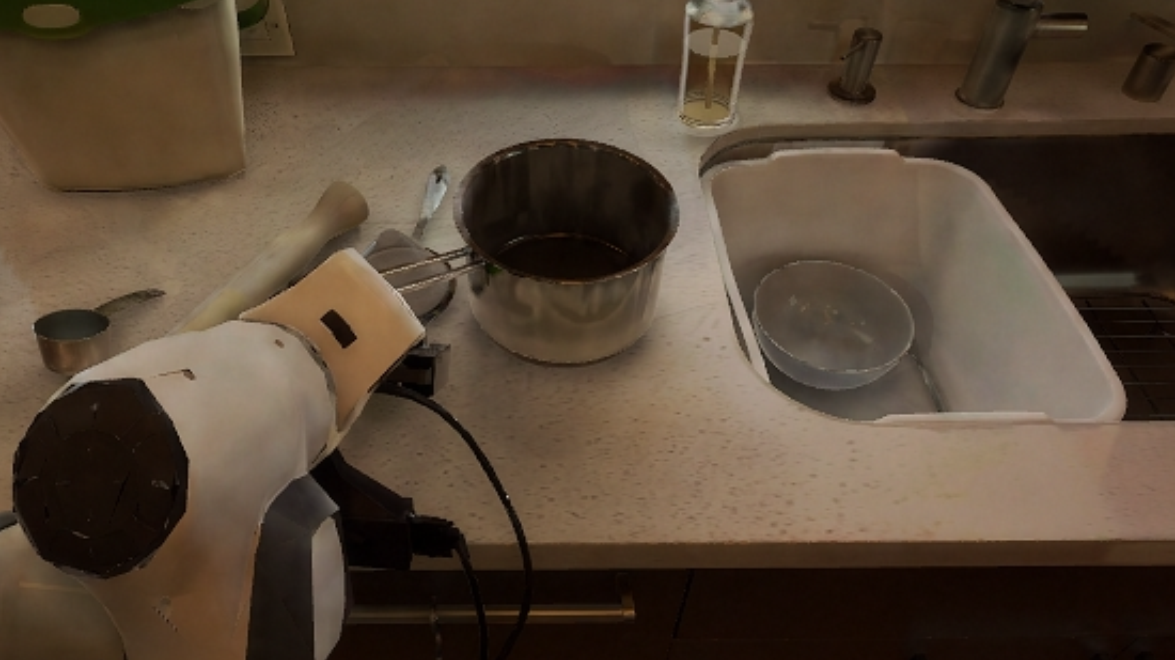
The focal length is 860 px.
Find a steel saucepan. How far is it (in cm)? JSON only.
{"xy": [524, 210], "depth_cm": 75.0}
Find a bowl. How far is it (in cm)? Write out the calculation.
Pixel: (804, 334)
Edge pixels: (754, 324), (913, 324)
Size in pixels = 913 − 754 = 159 px
Real size ≈ 17.3 cm
Distance = focal length × real size ÷ size in pixels = 860 × 17.3 ÷ 159 = 93.6 cm
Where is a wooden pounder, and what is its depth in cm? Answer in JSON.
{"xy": [347, 206], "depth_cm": 76.3}
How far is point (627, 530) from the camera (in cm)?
58.0
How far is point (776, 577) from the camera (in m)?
0.644
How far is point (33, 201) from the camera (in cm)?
82.5
